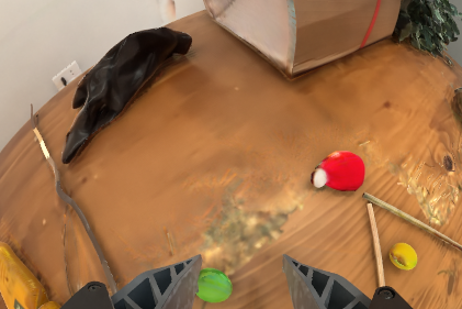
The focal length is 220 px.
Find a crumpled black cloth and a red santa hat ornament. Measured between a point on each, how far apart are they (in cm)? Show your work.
Crumpled black cloth: at (105, 78), depth ~ 18.7 cm
Red santa hat ornament: at (349, 173), depth ~ 16.9 cm
Gap across the image ~ 26.2 cm
Depth gap = 18.7 - 16.9 = 1.8 cm
Distance = sqrt(gap across the image**2 + depth gap**2) = sqrt(26.2**2 + 1.8**2) = 26.3 cm
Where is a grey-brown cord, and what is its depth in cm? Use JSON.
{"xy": [99, 253], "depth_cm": 15.3}
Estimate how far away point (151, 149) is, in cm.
20.0
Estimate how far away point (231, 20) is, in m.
0.258
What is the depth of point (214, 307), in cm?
15.0
